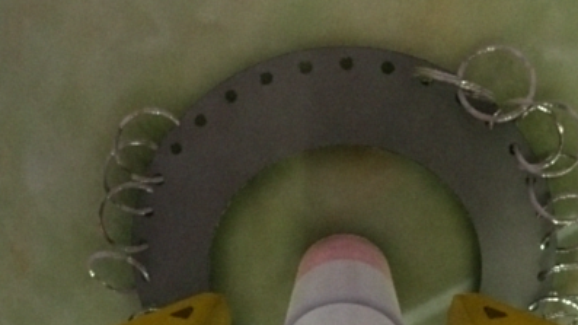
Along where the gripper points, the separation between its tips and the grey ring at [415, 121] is 0.034 m.
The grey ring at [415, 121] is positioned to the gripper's right.
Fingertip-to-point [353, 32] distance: 0.076 m.
